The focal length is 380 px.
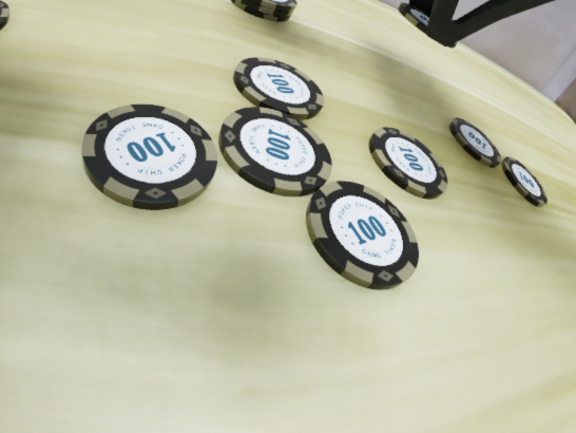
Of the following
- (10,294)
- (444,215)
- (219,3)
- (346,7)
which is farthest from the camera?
(346,7)

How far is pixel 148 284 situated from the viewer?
0.271ft

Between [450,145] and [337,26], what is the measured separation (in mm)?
118

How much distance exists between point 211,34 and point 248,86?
0.156 ft

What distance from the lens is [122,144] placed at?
0.328 ft

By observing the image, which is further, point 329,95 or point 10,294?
point 329,95

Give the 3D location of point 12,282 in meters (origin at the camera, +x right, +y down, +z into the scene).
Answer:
(-0.060, 0.014, 0.068)

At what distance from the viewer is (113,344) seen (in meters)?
0.071

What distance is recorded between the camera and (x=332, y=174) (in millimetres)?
134

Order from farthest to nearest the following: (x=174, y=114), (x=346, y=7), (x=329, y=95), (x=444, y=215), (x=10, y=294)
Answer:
(x=346, y=7) > (x=329, y=95) > (x=444, y=215) > (x=174, y=114) > (x=10, y=294)

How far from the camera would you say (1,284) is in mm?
67

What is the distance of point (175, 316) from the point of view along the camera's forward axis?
0.081 m

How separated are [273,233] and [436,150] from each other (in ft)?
0.376

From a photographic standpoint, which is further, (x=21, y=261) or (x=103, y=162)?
(x=103, y=162)

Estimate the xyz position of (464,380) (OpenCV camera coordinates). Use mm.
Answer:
(52, 49, 99)

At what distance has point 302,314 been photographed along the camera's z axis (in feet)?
0.308

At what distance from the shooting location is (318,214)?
0.113 m

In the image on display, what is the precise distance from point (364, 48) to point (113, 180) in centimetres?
20.0

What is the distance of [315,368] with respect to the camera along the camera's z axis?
0.086m

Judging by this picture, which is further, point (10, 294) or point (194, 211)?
point (194, 211)

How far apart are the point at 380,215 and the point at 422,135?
0.270 feet

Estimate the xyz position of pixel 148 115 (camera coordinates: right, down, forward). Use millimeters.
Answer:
(-44, -31, 111)

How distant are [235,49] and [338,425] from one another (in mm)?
156
